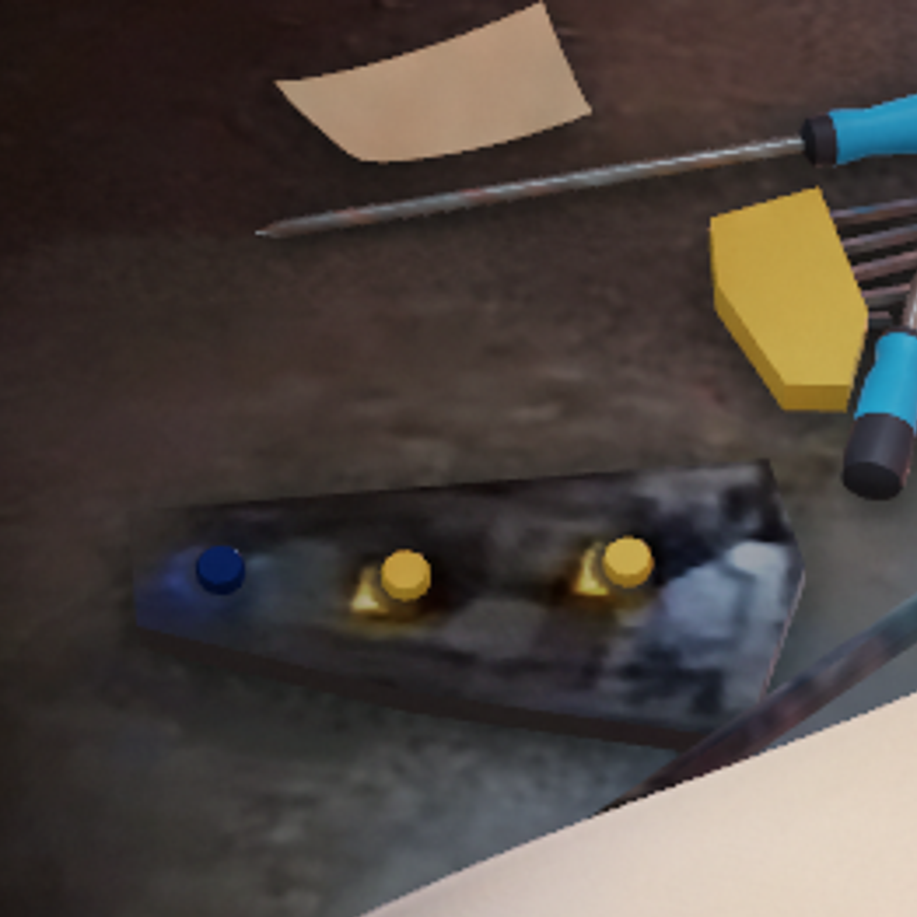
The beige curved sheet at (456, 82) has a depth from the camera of 1.5m.
